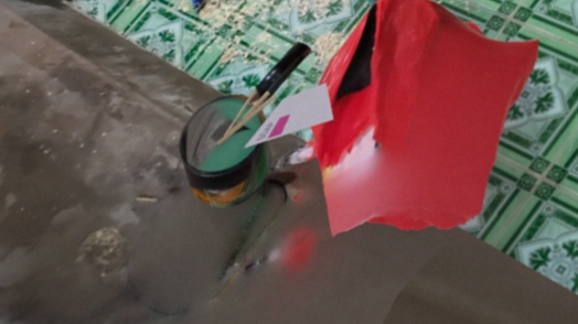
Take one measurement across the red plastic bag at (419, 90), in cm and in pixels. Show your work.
Actual size: about 50.3 cm
Endpoints: (372, 222), (449, 11)
Size in the image = sqrt((449 - 372)^2 + (222 - 11)^2) = 225 px
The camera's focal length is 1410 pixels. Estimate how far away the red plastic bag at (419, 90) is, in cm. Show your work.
Distance = focal length * actual size / size in the image = 1410 * 50.3 / 225 = 315.2 cm
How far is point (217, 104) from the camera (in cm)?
315.1
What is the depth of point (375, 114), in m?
2.991
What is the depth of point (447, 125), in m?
2.973
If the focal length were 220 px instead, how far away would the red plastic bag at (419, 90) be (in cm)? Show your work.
Distance = focal length * actual size / size in the image = 220 * 50.3 / 225 = 49.2 cm
